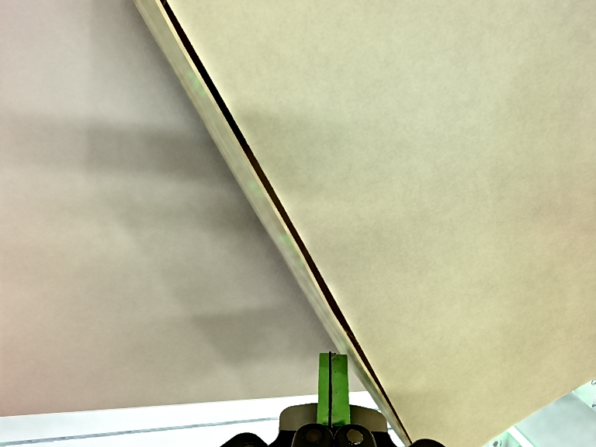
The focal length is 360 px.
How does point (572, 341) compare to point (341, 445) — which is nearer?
point (341, 445)

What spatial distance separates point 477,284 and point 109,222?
0.513ft

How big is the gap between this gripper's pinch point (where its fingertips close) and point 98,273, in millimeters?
117

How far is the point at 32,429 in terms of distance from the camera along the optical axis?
12.37 inches

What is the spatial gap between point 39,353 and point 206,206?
104mm

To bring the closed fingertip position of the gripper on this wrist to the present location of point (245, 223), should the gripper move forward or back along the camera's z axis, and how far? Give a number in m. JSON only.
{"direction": "forward", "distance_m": 0.036}

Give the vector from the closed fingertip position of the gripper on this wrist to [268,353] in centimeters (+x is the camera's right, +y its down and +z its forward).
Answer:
(-3.1, 1.2, 5.8)

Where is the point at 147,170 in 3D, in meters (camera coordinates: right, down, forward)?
(-0.070, -0.025, 0.166)

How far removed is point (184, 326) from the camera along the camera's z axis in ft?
0.619

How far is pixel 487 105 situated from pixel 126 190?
0.148 meters

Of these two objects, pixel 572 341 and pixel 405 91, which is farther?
pixel 572 341

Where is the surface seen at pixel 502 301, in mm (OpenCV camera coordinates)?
(72, 27, 126)

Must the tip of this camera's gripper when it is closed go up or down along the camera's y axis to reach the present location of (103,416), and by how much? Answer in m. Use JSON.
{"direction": "down", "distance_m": 0.114}

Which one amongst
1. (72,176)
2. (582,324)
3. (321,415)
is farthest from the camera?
(72,176)

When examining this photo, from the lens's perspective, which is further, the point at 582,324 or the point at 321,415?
the point at 582,324

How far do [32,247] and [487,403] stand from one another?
0.659 ft

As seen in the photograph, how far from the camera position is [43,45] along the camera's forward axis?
14.4cm

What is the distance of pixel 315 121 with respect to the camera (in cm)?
9.5

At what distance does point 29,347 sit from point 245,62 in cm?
16.9

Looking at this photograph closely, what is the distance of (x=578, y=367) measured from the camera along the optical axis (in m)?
0.143

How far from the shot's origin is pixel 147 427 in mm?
346

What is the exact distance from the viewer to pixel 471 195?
11.1cm

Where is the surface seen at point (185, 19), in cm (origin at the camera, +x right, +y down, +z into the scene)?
(-2.6, -4.6, 8.2)

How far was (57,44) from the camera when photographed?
0.146m

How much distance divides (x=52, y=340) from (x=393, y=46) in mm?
190

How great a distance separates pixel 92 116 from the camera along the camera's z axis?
155 millimetres

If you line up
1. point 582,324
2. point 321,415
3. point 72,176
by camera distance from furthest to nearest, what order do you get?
point 72,176
point 582,324
point 321,415
